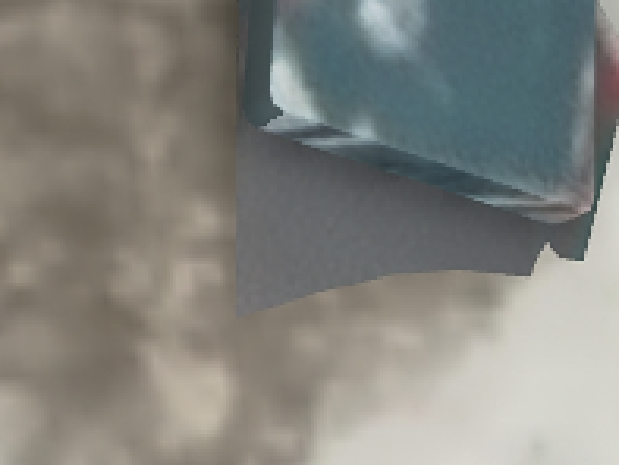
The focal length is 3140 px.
1. From the camera, how far is the small blue block at x=491, y=42 in millimetres?
348 mm
2. What's the depth to the spot at x=432, y=86 in millimetres?
343 mm
3. Looking at this photo, what's the depth of the spot at x=290, y=168 in millimetres?
342 mm
4. Estimate the camera's range to the spot at x=303, y=249. I need it in millimetres.
340 mm
5. Find the depth of the spot at x=309, y=1. I need it in millimetres.
339 mm
6. Compute the depth of the spot at x=397, y=98 in camera coordinates. I need it in millimetres.
341 mm
7. So how far is the spot at x=290, y=168 from the small blue block at x=491, y=42 in millimetres?
27 mm
